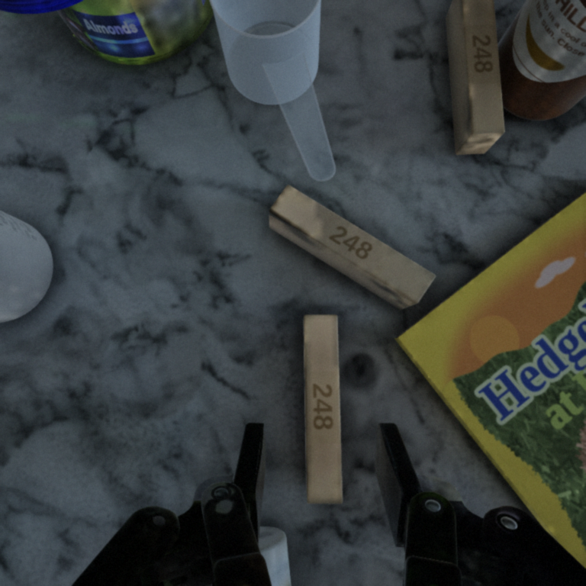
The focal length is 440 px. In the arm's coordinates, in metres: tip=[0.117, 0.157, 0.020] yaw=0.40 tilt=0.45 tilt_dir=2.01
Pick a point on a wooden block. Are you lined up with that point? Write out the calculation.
Wooden block: at (315, 392)
Going straight down, the gripper lands at: (318, 437)
Offset right in the picture ≈ -0.001 m
Offset up in the picture ≈ 0.018 m
Picture right, in the arm's axes = (cos(yaw), sin(yaw)) = (cos(0.40), sin(0.40)) = (0.921, 0.389)
Picture up, in the arm's axes = (-sin(yaw), cos(yaw)) = (-0.389, 0.921)
Move = offset right × picture right + offset up × picture up = -0.001 × (0.921, 0.389) + 0.018 × (-0.389, 0.921) = (-0.008, 0.016) m
Target = tip + move = (0.117, 0.157) + (-0.008, 0.016) = (0.109, 0.173) m
Length of the move = √((-0.008)² + 0.016²) = 0.018 m
Lined up (within 0.02 m)? 0.018 < 0.02, so yes
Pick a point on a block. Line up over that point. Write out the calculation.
Block: at (468, 26)
Going straight down, the gripper lands at: (318, 437)
Offset right in the picture ≈ 0.070 m
Offset up in the picture ≈ 0.181 m
Picture right, in the arm's axes = (cos(yaw), sin(yaw)) = (cos(0.40), sin(0.40)) = (0.921, 0.389)
Picture up, in the arm's axes = (-sin(yaw), cos(yaw)) = (-0.389, 0.921)
Move = offset right × picture right + offset up × picture up = 0.070 × (0.921, 0.389) + 0.181 × (-0.389, 0.921) = (-0.006, 0.194) m
Target = tip + move = (0.117, 0.157) + (-0.006, 0.194) = (0.111, 0.351) m
Length of the move = √((-0.006)² + 0.194²) = 0.194 m
Lined up already (within 0.02 m)? 0.194 ≥ 0.02, so no
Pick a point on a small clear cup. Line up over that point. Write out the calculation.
Small clear cup: at (264, 55)
Going straight down, the gripper lands at: (318, 437)
Offset right in the picture ≈ -0.022 m
Offset up in the picture ≈ 0.159 m
Picture right, in the arm's axes = (cos(yaw), sin(yaw)) = (cos(0.40), sin(0.40)) = (0.921, 0.389)
Picture up, in the arm's axes = (-sin(yaw), cos(yaw)) = (-0.389, 0.921)
Move = offset right × picture right + offset up × picture up = -0.022 × (0.921, 0.389) + 0.159 × (-0.389, 0.921) = (-0.082, 0.138) m
Target = tip + move = (0.117, 0.157) + (-0.082, 0.138) = (0.035, 0.295) m
Length of the move = √((-0.082)² + 0.138²) = 0.161 m
Lined up already (within 0.02 m)? 0.161 ≥ 0.02, so no
